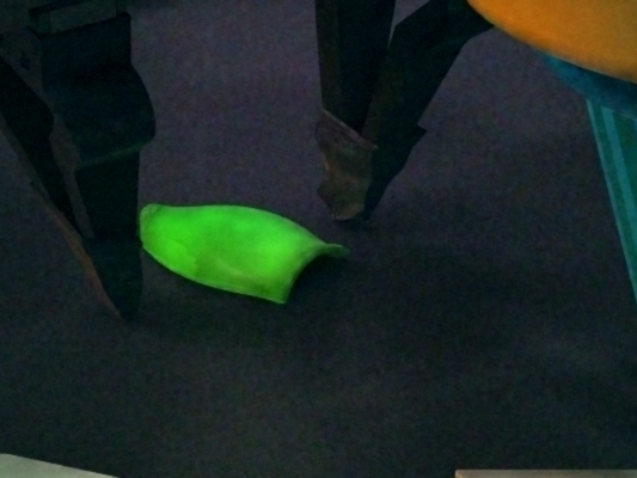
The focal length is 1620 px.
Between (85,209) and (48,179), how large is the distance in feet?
0.064

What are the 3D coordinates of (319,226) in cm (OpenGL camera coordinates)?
(0.0, 0.3, -41.2)

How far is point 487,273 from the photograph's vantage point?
38.2cm

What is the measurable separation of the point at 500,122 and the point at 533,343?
12.6 centimetres

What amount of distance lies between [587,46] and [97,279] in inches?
8.07

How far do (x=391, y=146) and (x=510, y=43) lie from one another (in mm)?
145

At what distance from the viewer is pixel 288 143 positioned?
1.514ft

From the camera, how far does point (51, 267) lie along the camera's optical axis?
1.322 ft

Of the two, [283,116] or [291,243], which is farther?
[283,116]

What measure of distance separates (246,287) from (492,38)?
0.180 metres

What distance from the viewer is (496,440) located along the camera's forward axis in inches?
12.55

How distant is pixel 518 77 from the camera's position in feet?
1.622

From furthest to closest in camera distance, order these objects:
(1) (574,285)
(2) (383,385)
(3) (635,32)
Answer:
(1) (574,285) → (2) (383,385) → (3) (635,32)

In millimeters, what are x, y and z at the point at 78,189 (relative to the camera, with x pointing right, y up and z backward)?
(-50, 10, -336)

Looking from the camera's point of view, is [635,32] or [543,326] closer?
[635,32]

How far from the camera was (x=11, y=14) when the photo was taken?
11.68 inches

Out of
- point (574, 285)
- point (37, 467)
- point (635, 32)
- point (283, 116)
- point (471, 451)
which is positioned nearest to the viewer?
point (635, 32)

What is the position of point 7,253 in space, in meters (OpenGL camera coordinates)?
(-0.079, -0.004, -0.412)

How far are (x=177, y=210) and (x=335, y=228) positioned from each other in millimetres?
40

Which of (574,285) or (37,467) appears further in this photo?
(574,285)

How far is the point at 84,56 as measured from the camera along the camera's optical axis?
1.026 ft

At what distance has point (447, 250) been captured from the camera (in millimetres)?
394

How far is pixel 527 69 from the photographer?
1.638 ft
